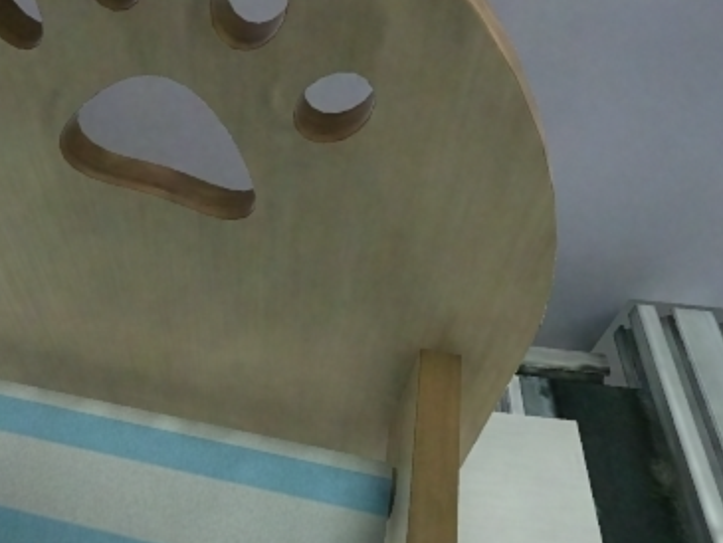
| 3D distance between the spot at pixel <141, 444> and the spot at pixel <395, 268> (metres) | 0.090 |
| the spot at pixel <349, 419> range from camera (metres) | 0.225 |
| estimated depth of the spot at pixel <137, 64> (metres) | 0.129 |
| measured distance the spot at pixel <349, 419> to the spot at pixel <480, 329> (metres) | 0.068 |
| depth at the spot at pixel <165, 482> (metres) | 0.174 |
| the spot at pixel <137, 64>–the spot at pixel <165, 482> distance (metres) | 0.114 |
| measured depth of the spot at pixel <395, 268> (metres) | 0.166 |
